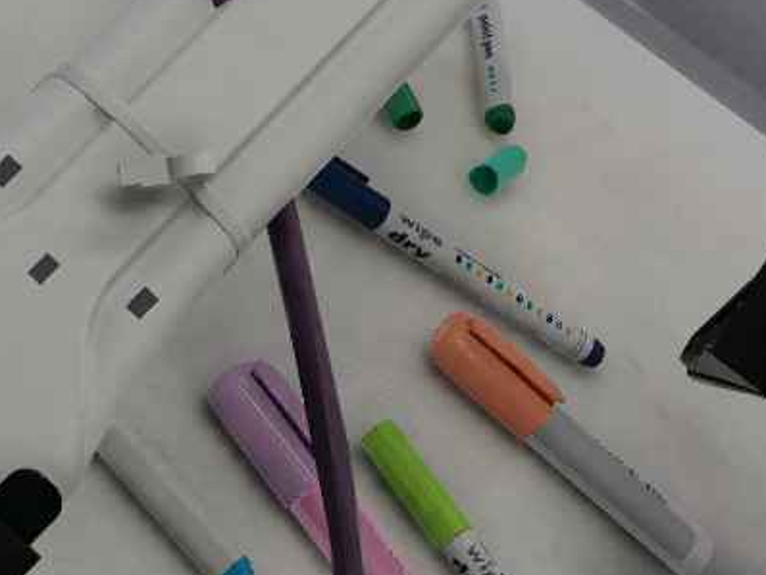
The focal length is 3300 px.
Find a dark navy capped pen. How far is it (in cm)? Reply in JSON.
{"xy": [484, 281], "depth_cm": 113.8}
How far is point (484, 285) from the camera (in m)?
1.138
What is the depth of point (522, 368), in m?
1.094
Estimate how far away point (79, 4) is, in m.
1.075
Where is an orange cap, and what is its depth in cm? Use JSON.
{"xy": [528, 385], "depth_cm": 109.6}
